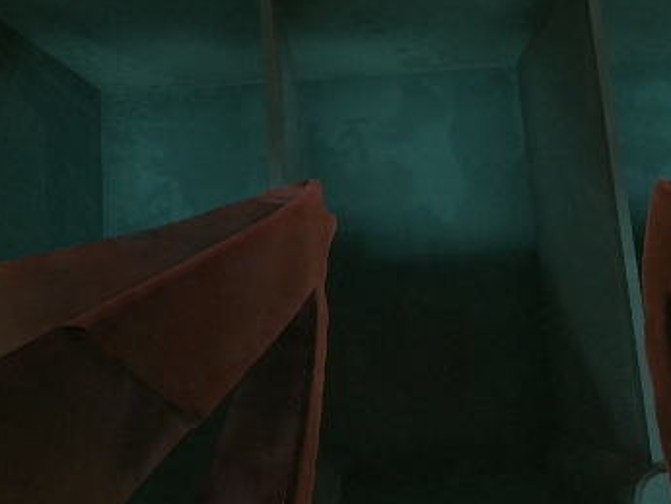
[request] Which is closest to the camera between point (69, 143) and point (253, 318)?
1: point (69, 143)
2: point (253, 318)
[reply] 2
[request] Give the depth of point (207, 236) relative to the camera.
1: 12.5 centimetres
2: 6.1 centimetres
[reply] 2
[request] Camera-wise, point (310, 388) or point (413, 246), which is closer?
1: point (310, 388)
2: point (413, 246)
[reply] 1
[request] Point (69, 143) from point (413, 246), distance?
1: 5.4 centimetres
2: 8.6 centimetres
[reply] 2
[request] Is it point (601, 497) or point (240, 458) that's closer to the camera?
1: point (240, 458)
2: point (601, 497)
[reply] 1
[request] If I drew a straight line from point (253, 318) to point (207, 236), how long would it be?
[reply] 0.6 centimetres
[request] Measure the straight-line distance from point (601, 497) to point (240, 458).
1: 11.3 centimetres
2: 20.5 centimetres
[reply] 1
